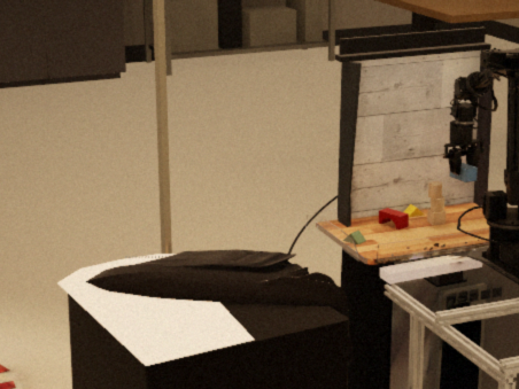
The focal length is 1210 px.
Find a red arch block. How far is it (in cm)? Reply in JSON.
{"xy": [384, 216], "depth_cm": 259.1}
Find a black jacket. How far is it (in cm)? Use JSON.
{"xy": [214, 270], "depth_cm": 240.4}
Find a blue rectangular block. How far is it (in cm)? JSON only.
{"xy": [469, 176], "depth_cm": 253.0}
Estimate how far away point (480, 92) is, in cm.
242.6
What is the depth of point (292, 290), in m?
2.320
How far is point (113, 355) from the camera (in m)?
2.230
